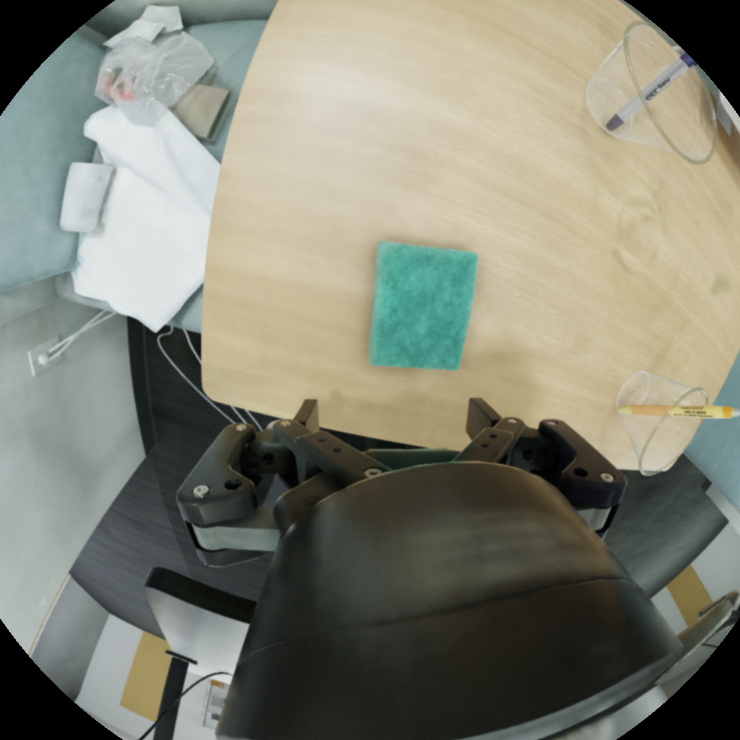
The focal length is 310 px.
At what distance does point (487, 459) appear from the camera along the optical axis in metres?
0.09

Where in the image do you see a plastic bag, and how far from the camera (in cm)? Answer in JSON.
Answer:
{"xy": [165, 88], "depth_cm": 25.0}

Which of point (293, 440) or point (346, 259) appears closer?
point (293, 440)

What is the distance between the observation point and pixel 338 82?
13.0cm

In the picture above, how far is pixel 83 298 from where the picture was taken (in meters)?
0.45

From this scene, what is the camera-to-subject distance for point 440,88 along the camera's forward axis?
0.13 metres

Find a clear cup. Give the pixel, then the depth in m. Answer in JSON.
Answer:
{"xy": [645, 389], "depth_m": 0.198}

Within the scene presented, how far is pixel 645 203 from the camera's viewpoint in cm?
15.2

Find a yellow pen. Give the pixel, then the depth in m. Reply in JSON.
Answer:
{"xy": [712, 413], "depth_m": 0.148}

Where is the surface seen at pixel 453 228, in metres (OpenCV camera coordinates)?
(0.053, -0.090, 0.176)

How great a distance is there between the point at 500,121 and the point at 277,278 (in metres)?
0.18

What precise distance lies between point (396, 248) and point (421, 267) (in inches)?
0.72

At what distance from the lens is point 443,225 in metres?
0.17

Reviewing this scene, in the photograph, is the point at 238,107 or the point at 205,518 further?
the point at 238,107

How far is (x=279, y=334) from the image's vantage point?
0.21 metres

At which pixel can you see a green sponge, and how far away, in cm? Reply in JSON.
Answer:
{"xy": [418, 277], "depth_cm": 17.4}

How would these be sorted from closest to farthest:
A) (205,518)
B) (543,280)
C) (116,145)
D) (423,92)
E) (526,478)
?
(526,478) < (205,518) < (423,92) < (543,280) < (116,145)

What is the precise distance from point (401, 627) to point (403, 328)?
17.7 centimetres

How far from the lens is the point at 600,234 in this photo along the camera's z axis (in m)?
0.17

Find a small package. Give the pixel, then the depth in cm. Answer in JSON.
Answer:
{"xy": [94, 180], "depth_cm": 30.7}

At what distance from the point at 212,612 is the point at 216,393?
16.8 centimetres

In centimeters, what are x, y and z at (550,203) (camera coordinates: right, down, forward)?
(12.3, -11.3, 16.3)
